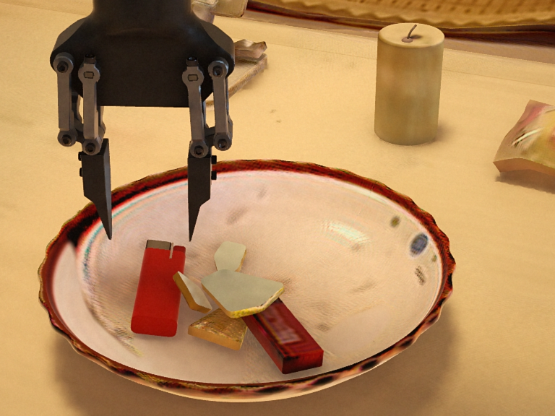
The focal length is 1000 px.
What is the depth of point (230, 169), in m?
0.660
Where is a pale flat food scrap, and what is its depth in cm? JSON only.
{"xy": [233, 289], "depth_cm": 55.3}
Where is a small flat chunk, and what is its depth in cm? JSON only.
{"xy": [225, 253], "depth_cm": 60.9}
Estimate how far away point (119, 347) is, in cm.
53.2
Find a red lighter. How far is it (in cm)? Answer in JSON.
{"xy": [152, 314], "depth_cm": 54.0}
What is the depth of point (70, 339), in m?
0.500
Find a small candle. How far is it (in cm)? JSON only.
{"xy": [399, 107], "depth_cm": 75.9}
